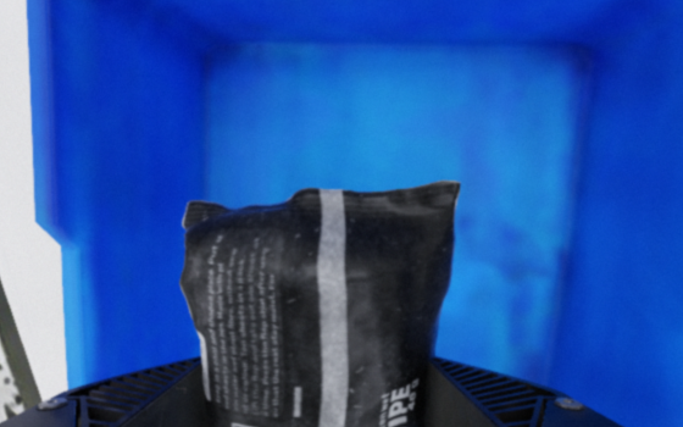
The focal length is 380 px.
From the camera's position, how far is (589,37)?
0.16m

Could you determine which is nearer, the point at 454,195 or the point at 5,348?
the point at 454,195

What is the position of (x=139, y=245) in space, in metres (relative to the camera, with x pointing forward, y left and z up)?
(0.175, 0.096, -0.016)

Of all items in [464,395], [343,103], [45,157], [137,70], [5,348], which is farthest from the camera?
[5,348]

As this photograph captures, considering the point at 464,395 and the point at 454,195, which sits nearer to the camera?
the point at 464,395

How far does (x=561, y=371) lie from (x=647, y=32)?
141 millimetres

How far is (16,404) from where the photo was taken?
1295mm

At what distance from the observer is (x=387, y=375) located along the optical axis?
4.18 inches

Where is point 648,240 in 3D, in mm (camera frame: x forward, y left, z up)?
(133, -105, -10)

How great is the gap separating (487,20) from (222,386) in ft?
0.54

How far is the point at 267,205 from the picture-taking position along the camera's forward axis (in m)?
0.12

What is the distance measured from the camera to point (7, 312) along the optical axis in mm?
1249

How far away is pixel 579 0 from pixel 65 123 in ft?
0.63

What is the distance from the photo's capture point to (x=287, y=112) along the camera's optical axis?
19.6 centimetres

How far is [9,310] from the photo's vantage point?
1247 millimetres

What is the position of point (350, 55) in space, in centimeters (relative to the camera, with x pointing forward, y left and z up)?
(18.6, -0.4, 7.7)

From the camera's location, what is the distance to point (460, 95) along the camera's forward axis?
0.18 m

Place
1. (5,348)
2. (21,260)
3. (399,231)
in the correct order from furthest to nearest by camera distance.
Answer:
(5,348), (21,260), (399,231)

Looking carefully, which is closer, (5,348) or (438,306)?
(438,306)

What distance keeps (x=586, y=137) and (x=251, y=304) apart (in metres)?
0.16

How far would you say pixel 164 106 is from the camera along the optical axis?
17.9 cm

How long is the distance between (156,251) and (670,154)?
8.30 inches

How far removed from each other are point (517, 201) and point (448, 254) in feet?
0.27
